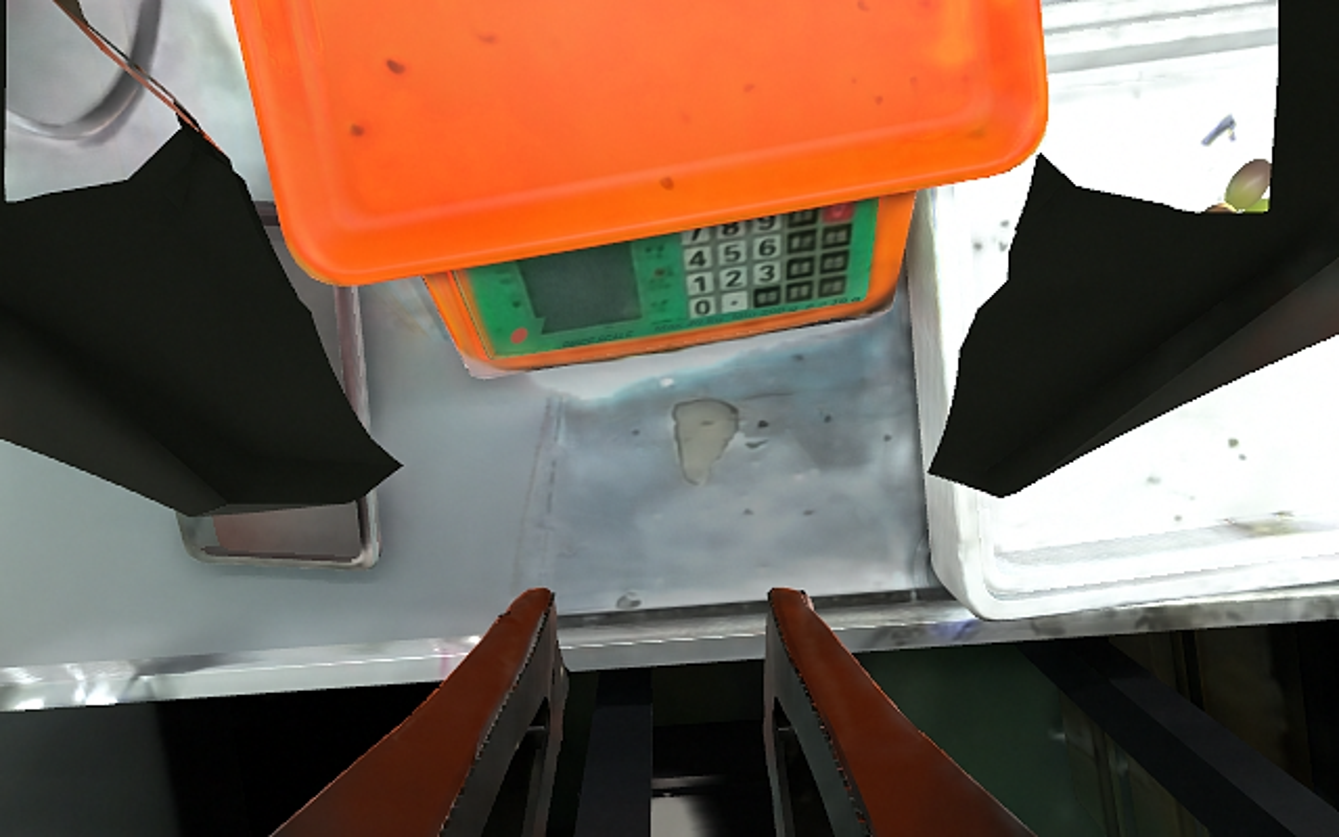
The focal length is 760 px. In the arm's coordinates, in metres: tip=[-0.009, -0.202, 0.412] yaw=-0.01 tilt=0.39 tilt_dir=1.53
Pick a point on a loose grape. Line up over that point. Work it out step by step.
Loose grape: at (1243, 183)
Going straight down, the gripper lands at: (659, 388)
Offset right in the picture ~ 0.299 m
Offset up in the picture ~ 0.109 m
Picture right, in the arm's axes = (cos(yaw), sin(yaw)) = (cos(-0.01), sin(-0.01)) = (1.000, -0.010)
Picture up, in the arm's axes = (-sin(yaw), cos(yaw)) = (0.010, 1.000)
Move = offset right * picture right + offset up * picture up = 0.299 * (1.000, -0.010) + 0.109 * (0.010, 1.000) = (0.300, 0.106) m
Target = tip + move = (-0.009, -0.202) + (0.300, 0.106) = (0.291, -0.096) m
Distance to move = sqrt(0.300**2 + 0.106**2) = 0.318 m
Lined up to begin with (within 0.02 m)? 0.318 >= 0.02, so no
